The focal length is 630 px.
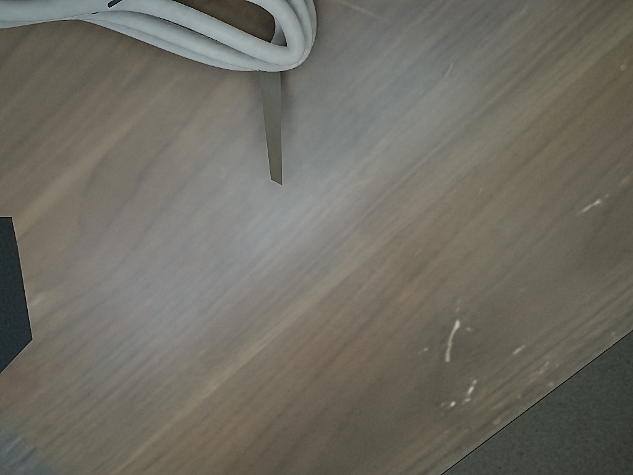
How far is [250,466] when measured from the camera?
299 millimetres

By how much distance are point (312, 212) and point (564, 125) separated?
0.108 m

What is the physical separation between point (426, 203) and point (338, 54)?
71 mm

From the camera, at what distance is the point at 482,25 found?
9.49 inches

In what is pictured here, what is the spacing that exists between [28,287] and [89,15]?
0.121 meters

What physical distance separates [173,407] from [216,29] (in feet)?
0.555

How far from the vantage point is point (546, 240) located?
26.9cm

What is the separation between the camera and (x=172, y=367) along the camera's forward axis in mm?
281

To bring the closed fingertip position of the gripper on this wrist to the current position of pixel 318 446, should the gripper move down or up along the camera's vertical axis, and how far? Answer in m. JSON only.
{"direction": "down", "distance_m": 0.093}

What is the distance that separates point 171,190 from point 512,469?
1305 mm

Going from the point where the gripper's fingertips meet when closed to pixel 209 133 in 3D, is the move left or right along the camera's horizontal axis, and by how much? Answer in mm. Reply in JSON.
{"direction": "left", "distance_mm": 45}

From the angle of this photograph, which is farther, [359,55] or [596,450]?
[596,450]

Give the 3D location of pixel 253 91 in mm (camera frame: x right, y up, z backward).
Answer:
(-25, 57, -246)

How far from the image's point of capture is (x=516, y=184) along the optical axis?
26.1 cm

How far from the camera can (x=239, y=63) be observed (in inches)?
8.98

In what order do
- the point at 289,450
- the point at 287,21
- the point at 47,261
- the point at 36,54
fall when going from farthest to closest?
1. the point at 289,450
2. the point at 47,261
3. the point at 36,54
4. the point at 287,21

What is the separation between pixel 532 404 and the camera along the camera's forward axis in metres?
0.294

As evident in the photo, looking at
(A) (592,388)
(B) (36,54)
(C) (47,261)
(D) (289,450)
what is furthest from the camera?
(A) (592,388)

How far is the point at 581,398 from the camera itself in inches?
51.35

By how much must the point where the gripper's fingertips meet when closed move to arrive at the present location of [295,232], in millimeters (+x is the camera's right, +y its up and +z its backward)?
(-12, 8, -170)

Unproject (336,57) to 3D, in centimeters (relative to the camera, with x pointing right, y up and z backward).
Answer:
(0.8, 7.0, -24.3)

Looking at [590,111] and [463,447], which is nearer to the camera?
[590,111]

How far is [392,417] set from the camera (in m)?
0.293

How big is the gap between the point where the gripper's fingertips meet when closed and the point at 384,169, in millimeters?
169

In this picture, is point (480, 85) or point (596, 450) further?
point (596, 450)

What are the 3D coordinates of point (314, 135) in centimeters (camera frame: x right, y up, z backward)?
(-0.1, 4.1, -25.2)

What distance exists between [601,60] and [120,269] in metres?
0.213
